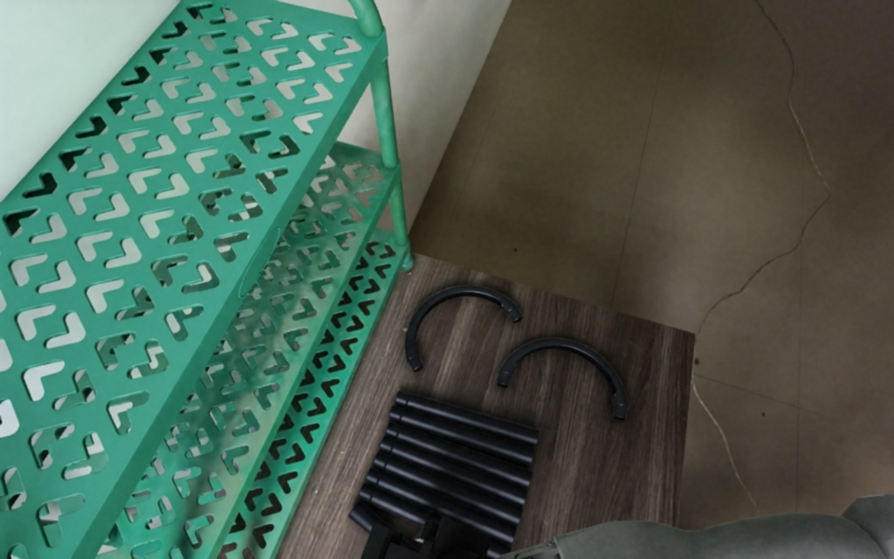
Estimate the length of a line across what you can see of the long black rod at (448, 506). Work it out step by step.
Physical span ≈ 21.0 cm
Edges: (368, 472), (515, 536)
Apparent span = √((515 - 368)² + (536 - 472)²) = 160 px
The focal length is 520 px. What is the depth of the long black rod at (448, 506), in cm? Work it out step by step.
Depth = focal length × physical span / apparent span = 520 × 21.0 / 160 = 68.2 cm
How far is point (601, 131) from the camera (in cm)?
202.9
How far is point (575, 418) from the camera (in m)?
0.768
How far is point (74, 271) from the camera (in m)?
0.367
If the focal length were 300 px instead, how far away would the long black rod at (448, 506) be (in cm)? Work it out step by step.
Depth = focal length × physical span / apparent span = 300 × 21.0 / 160 = 39.4 cm
